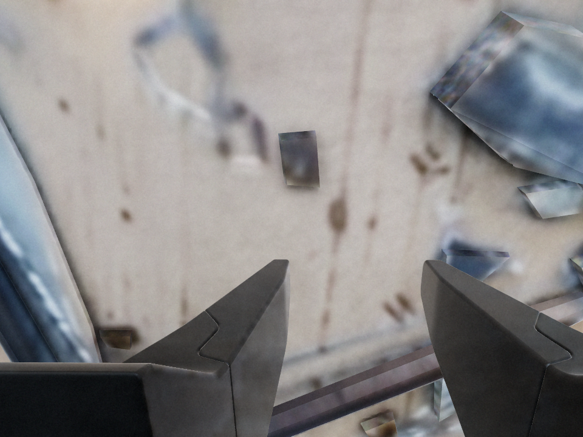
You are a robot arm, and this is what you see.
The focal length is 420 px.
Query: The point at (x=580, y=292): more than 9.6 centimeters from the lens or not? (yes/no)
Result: yes
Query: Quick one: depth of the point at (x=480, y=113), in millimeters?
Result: 153 millimeters from the camera.
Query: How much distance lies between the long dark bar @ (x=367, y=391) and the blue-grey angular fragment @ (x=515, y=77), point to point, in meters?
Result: I'd say 0.14 meters.
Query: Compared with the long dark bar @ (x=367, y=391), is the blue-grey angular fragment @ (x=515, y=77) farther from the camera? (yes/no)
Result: no
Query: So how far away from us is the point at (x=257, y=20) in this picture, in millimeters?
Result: 162 millimeters or so.
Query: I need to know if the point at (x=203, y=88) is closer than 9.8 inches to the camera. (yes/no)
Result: yes
